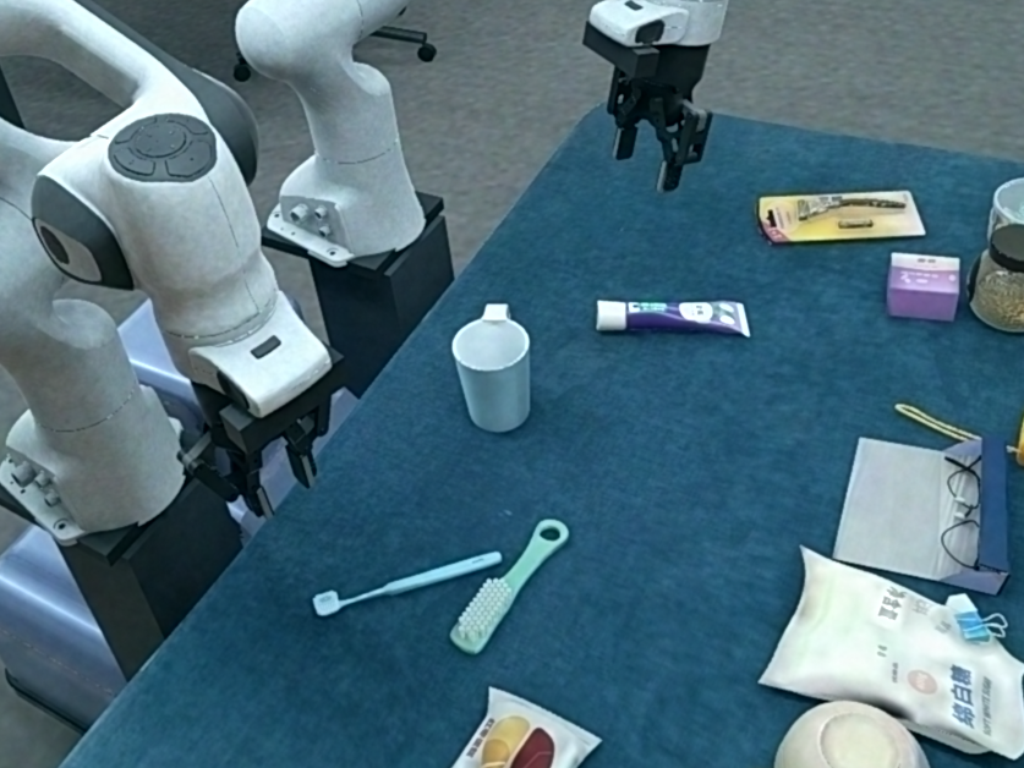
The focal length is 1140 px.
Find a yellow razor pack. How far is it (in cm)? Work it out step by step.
Position in the image: (896, 206)
Edges: (756, 221), (916, 211)
Size in the image = √((916 - 756)² + (221 - 211)²) = 160 px
Actual size ≈ 18.9 cm
Distance from the camera = focal length × actual size / size in the image = 1140 × 18.9 / 160 = 134.7 cm
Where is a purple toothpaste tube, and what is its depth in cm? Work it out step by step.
Position in the image: (729, 316)
Edges: (625, 313), (745, 318)
Size in the image = √((745 - 625)² + (318 - 313)²) = 120 px
Actual size ≈ 13.8 cm
Distance from the camera = focal length × actual size / size in the image = 1140 × 13.8 / 120 = 131.1 cm
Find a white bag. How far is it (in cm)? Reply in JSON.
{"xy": [881, 652], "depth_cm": 91.8}
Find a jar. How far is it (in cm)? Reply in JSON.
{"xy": [994, 286], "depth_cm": 119.8}
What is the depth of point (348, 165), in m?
1.44
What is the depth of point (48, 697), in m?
1.68
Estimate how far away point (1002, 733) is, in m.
0.86
